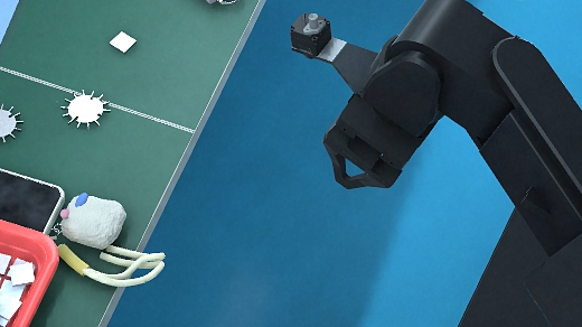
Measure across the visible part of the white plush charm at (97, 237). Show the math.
Actual size ~ 9.8 cm
Opposite edges: (67, 207), (143, 283)
Size in the image = sqrt((143 - 67)**2 + (283 - 207)**2) = 107 px
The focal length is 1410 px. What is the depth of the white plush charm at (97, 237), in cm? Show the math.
Distance from the camera = focal length * actual size / size in the image = 1410 * 9.8 / 107 = 129.1 cm
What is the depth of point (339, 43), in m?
1.151
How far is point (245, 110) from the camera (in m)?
2.266
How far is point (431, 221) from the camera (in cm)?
215.4
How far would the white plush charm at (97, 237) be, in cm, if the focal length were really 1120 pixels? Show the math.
Distance from the camera = focal length * actual size / size in the image = 1120 * 9.8 / 107 = 102.6 cm
